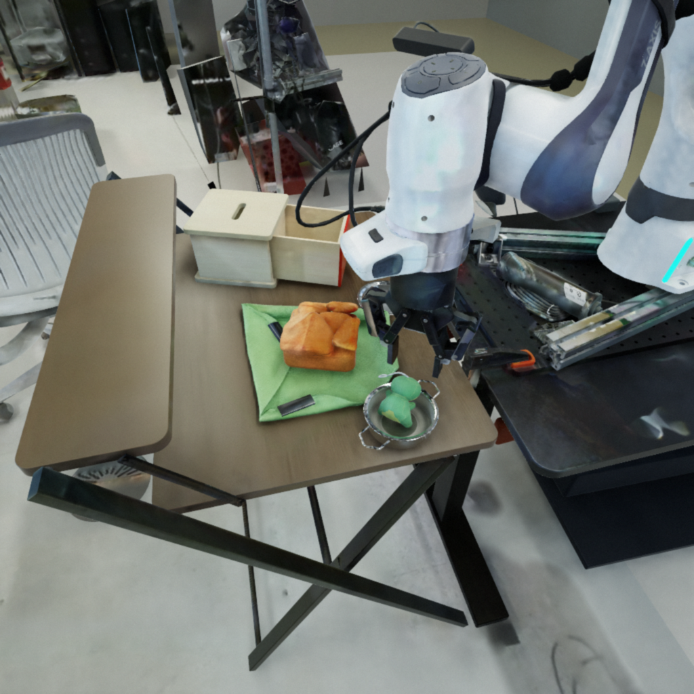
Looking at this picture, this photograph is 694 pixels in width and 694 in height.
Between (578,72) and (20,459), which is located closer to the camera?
(578,72)

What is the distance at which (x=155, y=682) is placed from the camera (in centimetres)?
105.8

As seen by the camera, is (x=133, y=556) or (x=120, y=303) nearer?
(x=120, y=303)

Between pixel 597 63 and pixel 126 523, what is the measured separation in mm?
613

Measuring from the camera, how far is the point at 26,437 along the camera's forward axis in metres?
0.51

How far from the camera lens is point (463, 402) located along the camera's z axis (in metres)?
0.70

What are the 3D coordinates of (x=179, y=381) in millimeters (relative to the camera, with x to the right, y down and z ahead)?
(-246, 51, 731)

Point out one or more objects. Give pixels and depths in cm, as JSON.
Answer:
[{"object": "green toy", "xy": [406, 391], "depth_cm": 65.6}, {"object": "orange block", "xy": [322, 336], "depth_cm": 71.1}, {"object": "grey cylinder", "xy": [552, 291], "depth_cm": 80.0}]

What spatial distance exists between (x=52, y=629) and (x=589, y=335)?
128.4cm

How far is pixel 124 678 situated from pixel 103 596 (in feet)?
0.65

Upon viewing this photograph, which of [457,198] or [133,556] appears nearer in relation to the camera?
[457,198]

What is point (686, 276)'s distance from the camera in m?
0.79

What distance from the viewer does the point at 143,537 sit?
4.230ft

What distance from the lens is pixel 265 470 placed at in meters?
0.62

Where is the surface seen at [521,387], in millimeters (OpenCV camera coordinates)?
(251, 58, 715)

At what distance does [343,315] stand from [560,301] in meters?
0.35

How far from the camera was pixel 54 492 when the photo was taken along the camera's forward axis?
472 millimetres

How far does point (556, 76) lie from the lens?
45.9 centimetres
